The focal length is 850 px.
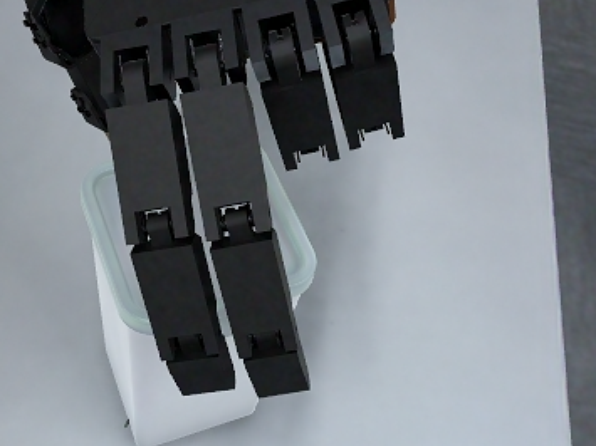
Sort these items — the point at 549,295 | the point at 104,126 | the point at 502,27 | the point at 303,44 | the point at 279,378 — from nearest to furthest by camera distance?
the point at 303,44, the point at 279,378, the point at 104,126, the point at 549,295, the point at 502,27

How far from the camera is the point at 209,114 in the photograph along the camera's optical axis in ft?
1.061

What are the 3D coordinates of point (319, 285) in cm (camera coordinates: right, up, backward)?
(1.6, -4.7, -62.6)

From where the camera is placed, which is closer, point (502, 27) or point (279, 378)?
point (279, 378)

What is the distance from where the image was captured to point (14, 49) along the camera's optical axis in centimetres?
71.6

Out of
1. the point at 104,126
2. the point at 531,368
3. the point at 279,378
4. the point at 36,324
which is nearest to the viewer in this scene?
the point at 279,378

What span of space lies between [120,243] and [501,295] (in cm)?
34.3

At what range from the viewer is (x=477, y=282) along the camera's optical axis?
2.139ft

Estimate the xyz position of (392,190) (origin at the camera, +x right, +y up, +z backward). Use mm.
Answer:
(77, 27, -693)

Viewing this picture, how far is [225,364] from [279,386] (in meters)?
0.025

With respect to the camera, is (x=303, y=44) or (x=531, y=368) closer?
(x=303, y=44)

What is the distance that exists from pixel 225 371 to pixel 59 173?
0.340m

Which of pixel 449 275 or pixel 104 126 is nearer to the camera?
pixel 104 126

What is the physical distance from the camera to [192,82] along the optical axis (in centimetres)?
32.7

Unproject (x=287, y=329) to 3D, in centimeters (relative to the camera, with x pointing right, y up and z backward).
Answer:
(-0.4, -4.3, -34.2)

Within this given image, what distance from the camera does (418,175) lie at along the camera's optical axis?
707 mm

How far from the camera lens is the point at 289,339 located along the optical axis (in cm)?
34.3

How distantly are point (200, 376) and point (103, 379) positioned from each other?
0.710ft

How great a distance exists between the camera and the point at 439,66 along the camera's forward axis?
0.791 meters

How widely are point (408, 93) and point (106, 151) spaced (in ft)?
0.903

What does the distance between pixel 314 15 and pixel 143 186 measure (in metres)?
0.098

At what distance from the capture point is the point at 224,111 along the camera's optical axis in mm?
323

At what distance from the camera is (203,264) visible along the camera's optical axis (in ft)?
1.133
